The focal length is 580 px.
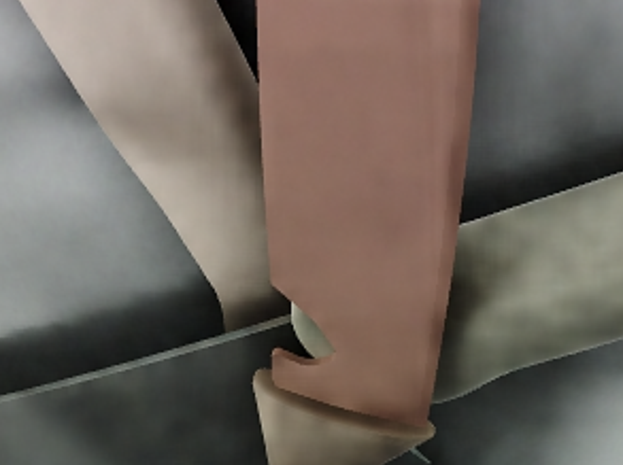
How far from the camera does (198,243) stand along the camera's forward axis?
87mm

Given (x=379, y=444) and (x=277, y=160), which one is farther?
(x=379, y=444)

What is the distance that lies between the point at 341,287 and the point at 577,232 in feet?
0.104

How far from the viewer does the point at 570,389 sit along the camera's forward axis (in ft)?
0.371

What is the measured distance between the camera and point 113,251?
4.06 inches

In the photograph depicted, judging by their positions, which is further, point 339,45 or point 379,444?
point 379,444

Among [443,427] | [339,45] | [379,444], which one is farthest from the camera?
[443,427]

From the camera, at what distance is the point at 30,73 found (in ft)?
0.280

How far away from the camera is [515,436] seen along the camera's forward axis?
4.83 inches

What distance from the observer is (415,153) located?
0.052 m

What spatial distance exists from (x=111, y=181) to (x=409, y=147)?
6.1 centimetres

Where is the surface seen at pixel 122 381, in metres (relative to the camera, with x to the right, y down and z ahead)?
(-0.032, 0.025, 0.091)

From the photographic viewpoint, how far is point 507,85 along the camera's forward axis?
80 mm

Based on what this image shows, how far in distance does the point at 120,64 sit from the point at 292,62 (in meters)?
0.034

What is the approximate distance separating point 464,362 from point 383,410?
0.014m

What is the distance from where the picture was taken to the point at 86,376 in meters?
0.092

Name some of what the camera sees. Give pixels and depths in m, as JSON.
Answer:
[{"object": "pink bladed paring knife", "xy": [339, 207], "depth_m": 0.058}]

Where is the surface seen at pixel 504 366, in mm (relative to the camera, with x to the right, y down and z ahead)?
(28, 20, 79)
